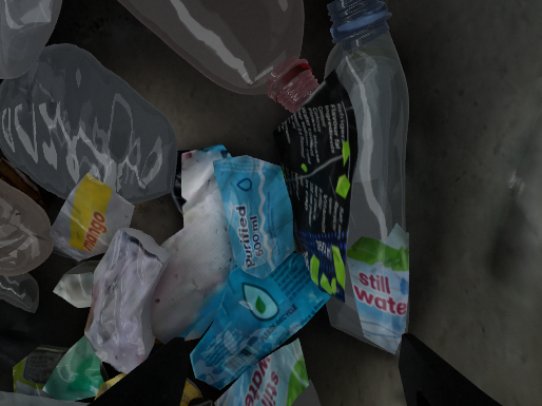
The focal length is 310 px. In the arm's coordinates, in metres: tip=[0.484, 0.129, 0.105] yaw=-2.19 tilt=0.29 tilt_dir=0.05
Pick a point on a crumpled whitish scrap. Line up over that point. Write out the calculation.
Crumpled whitish scrap: at (124, 301)
Spot straight below the gripper: (320, 268)
Error right in the picture ≈ -0.119 m
Error up in the picture ≈ -0.027 m
Picture right, in the arm's axes = (cos(yaw), sin(yaw)) = (cos(-2.19), sin(-2.19)) = (-0.580, -0.814)
Picture up, in the arm's axes = (-sin(yaw), cos(yaw)) = (0.814, -0.580)
Move = error right * picture right + error up * picture up = -0.119 * (-0.580, -0.814) + (-0.027) * (0.814, -0.580) = (0.047, 0.113) m
Target = tip + move = (0.484, 0.129) + (0.047, 0.113) = (0.531, 0.242) m
Distance to move = sqrt(0.047^2 + 0.113^2) = 0.122 m
Lined up to begin with (within 0.02 m)? 0.122 >= 0.02, so no
